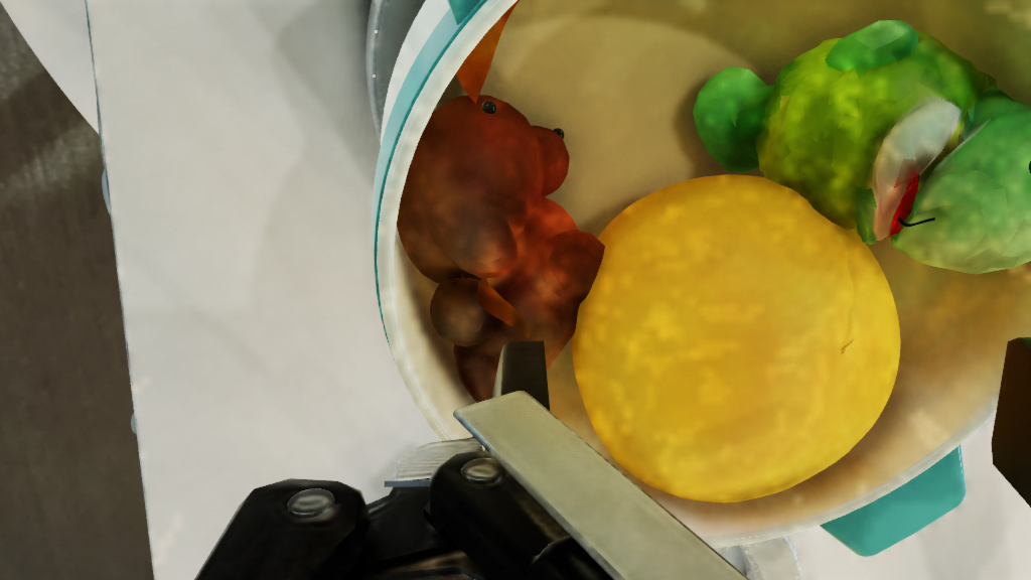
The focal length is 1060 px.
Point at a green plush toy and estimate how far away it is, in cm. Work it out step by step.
Pixel: (859, 110)
Edges: (838, 225), (937, 39)
Size in pixels = √((937 − 838)² + (225 − 39)²) = 211 px
Actual size ≈ 3.7 cm
Depth = focal length × actual size / size in pixels = 1060 × 3.7 / 211 = 18.6 cm
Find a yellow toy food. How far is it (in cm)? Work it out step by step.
Pixel: (703, 342)
Edges: (576, 379), (891, 293)
Size in pixels = √((891 − 576)² + (379 − 293)²) = 327 px
Actual size ≈ 6.0 cm
Depth = focal length × actual size / size in pixels = 1060 × 6.0 / 327 = 19.4 cm
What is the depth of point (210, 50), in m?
0.23
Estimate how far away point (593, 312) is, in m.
0.20
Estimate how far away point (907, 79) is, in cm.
18.5
